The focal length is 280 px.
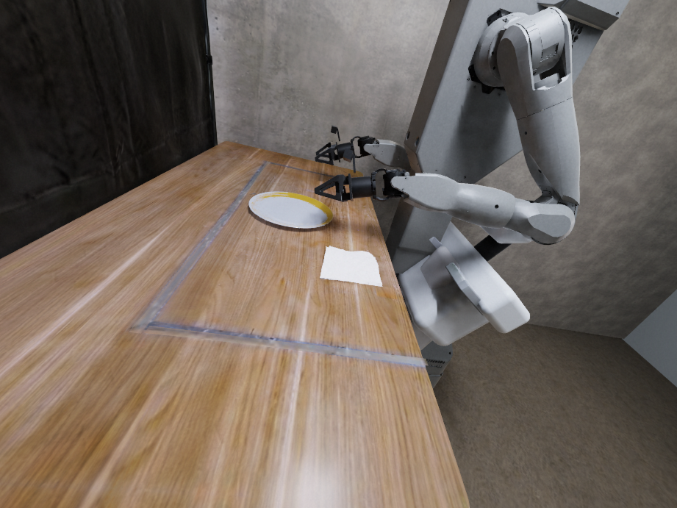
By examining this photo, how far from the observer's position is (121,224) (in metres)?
0.634

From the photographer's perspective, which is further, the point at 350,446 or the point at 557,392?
the point at 557,392

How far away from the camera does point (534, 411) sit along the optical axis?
4.850ft

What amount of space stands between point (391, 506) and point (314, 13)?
1621 mm

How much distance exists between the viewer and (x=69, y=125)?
567 millimetres

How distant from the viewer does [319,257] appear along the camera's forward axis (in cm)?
69.7

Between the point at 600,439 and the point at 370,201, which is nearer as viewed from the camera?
the point at 370,201

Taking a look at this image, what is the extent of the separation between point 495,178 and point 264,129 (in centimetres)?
131.2

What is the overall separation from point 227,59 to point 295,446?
155.5 cm

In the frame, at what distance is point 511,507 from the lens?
1061 millimetres

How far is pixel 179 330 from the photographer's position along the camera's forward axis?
1.407 feet

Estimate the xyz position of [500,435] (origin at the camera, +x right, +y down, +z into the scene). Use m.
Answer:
(0.801, 0.902, 1.315)

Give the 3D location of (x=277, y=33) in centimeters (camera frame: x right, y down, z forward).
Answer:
(-26.8, -97.1, 126.3)

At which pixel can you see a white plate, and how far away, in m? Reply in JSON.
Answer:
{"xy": [295, 211], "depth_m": 0.900}

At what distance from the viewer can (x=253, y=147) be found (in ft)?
4.867

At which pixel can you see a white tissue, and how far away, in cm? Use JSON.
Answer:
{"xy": [355, 272], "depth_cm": 67.0}

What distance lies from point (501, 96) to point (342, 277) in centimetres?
71.4

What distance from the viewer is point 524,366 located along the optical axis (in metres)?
1.763

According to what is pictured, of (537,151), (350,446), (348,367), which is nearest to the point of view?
(350,446)
